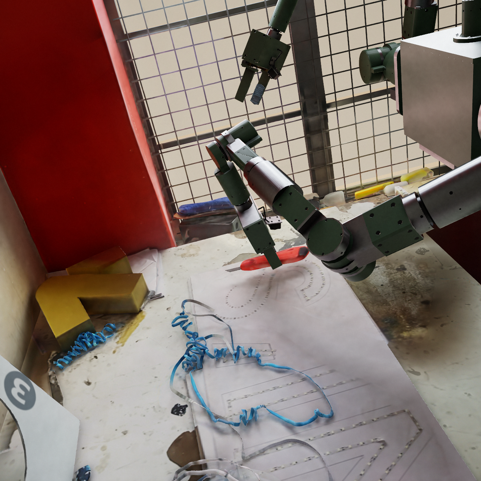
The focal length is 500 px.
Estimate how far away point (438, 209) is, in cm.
67.6
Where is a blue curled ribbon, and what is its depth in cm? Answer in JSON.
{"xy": [251, 351], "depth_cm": 92.1}
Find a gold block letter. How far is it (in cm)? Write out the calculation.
Pixel: (70, 314)
Edge pixels: (46, 320), (136, 273)
Size in the image = √((136 − 46)² + (320 − 273)²) = 102 px
Real size ≈ 21.8 cm
Depth = focal length × real size / size in the image = 500 × 21.8 / 102 = 106.9 cm
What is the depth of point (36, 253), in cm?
129.0
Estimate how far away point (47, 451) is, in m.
0.75
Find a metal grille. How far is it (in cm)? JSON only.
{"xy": [176, 202], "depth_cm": 147.2}
